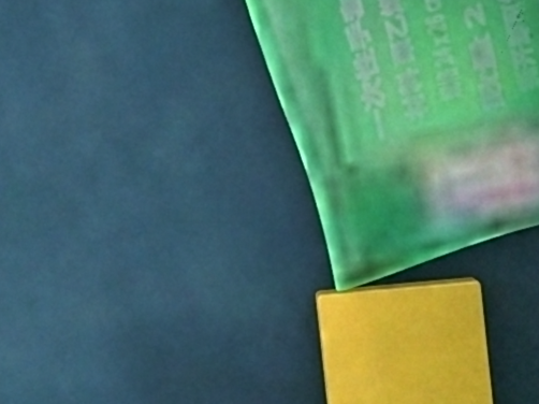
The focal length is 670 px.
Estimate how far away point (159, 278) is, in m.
0.16
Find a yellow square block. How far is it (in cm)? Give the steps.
Position in the image: (405, 345)
Edge pixels: (324, 373), (488, 358)
Apparent span = sqrt((488 - 324)^2 + (373 - 358)^2) = 165 px
Real span: about 3.6 cm
Depth = focal length * real span / apparent span = 670 * 3.6 / 165 = 14.6 cm
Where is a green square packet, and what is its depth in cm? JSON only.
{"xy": [509, 69], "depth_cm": 14.3}
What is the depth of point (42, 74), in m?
0.16
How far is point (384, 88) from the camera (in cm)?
14.6
